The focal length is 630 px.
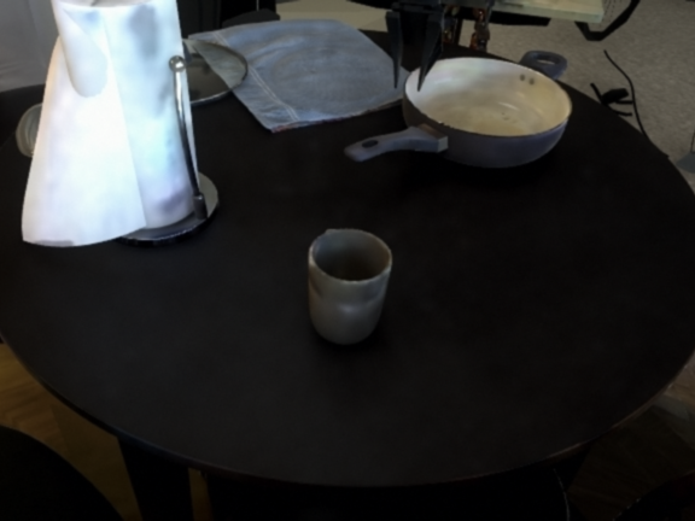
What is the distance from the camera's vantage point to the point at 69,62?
677mm

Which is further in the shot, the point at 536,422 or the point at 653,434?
the point at 653,434

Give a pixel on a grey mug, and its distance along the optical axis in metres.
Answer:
[346,296], 0.636 metres

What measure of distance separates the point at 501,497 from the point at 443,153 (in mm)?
508

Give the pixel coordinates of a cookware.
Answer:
[513,129]

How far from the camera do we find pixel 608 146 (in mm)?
1062

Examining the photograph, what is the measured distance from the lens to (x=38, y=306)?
71.3cm

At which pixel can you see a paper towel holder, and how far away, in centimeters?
(209, 211), 83.9 centimeters

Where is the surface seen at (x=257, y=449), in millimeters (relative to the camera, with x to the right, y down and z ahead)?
(-86, 181, 600)

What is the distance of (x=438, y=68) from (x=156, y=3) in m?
0.588

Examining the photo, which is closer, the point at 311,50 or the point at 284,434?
the point at 284,434

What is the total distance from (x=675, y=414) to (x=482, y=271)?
1053 millimetres

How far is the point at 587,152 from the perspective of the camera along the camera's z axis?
1.043 metres

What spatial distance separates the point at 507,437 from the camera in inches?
24.84

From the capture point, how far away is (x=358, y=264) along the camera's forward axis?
0.715m

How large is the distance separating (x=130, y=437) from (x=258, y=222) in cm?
35.0

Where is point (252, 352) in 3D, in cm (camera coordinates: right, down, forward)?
(-10.4, 10.1, 68.6)

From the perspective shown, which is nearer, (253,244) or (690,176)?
(253,244)

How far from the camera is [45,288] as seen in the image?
0.735 m

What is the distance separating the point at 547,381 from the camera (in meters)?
0.686
